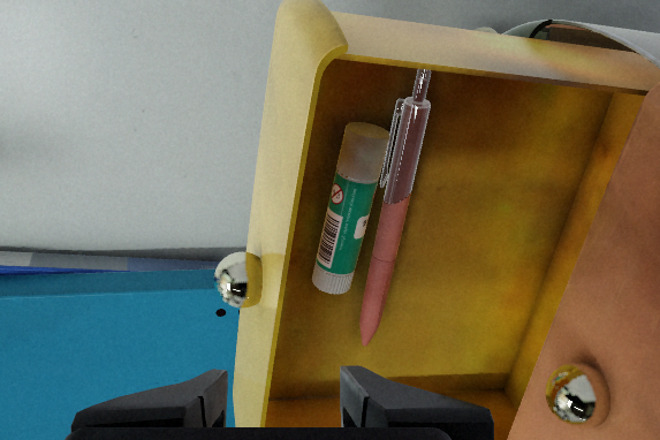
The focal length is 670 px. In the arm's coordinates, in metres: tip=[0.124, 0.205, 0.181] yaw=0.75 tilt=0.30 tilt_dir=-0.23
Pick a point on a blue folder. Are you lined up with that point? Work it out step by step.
Blue folder: at (31, 263)
Spot straight below the gripper: (226, 127)
Error right in the picture ≈ -0.122 m
Error up in the picture ≈ -0.072 m
Picture right, in the arm's axes = (cos(yaw), sin(yaw)) = (cos(0.75), sin(0.75)) = (0.732, 0.682)
Picture up, in the arm's axes = (-sin(yaw), cos(yaw)) = (-0.682, 0.732)
Move = error right × picture right + error up × picture up = -0.122 × (0.732, 0.682) + (-0.072) × (-0.682, 0.732) = (-0.040, -0.136) m
New position = tip + move = (0.124, 0.205) + (-0.040, -0.136) = (0.084, 0.069) m
Distance to move = √((-0.040)² + (-0.136)²) = 0.142 m
Lined up (within 0.02 m)? 0.142 ≥ 0.02, so no
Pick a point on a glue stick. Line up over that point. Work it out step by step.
Glue stick: at (333, 278)
Spot straight below the gripper: (226, 127)
Error right in the picture ≈ 0.039 m
Error up in the picture ≈ -0.033 m
Picture right, in the arm's axes = (cos(yaw), sin(yaw)) = (cos(0.75), sin(0.75)) = (0.732, 0.682)
Picture up, in the arm's axes = (-sin(yaw), cos(yaw)) = (-0.682, 0.732)
Move = error right × picture right + error up × picture up = 0.039 × (0.732, 0.682) + (-0.033) × (-0.682, 0.732) = (0.051, 0.002) m
New position = tip + move = (0.124, 0.205) + (0.051, 0.002) = (0.175, 0.207) m
Distance to move = √(0.051² + 0.002²) = 0.051 m
Lined up before moving (within 0.02 m)? 0.051 ≥ 0.02, so no
